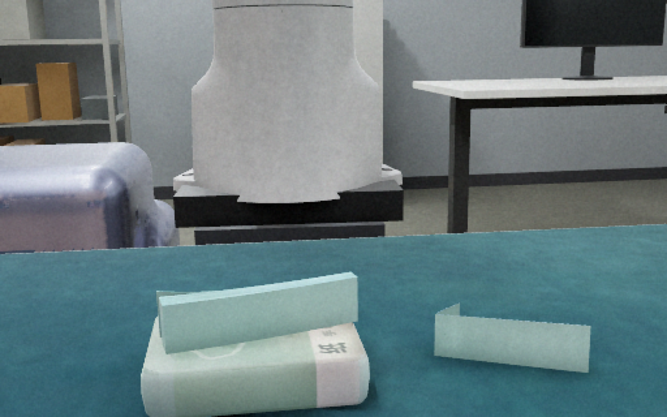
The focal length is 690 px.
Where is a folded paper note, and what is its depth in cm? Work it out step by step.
Pixel: (478, 336)
Endpoints: (435, 328), (589, 346)
Apparent size = sqrt((589 - 435)^2 + (346 - 328)^2) = 155 px
Physical size: about 6.0 cm
Distance = focal length * physical size / apparent size = 690 * 6.0 / 155 = 26.7 cm
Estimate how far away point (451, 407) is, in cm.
24.7
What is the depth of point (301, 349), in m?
0.251
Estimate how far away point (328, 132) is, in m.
0.513
